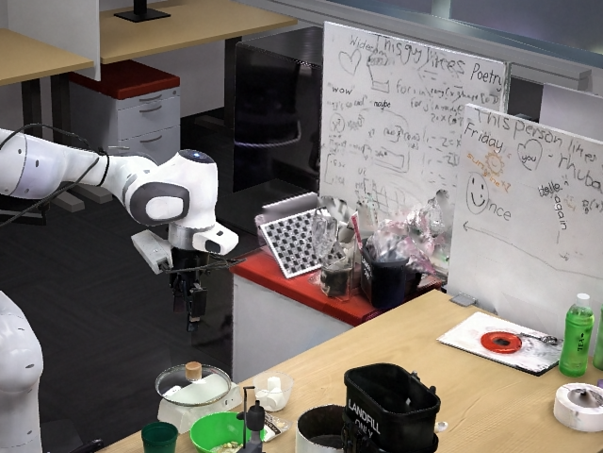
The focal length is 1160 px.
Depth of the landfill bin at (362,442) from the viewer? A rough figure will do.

About 2.1 meters

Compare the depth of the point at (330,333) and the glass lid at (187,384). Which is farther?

The point at (330,333)

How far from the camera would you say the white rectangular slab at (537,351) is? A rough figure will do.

About 2.9 meters

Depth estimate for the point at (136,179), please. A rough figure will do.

About 2.1 meters

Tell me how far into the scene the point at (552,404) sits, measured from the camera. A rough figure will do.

About 2.7 meters

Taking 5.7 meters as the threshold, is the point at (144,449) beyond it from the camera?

No

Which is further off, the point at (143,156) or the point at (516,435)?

The point at (516,435)

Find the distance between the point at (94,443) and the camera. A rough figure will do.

About 2.4 meters

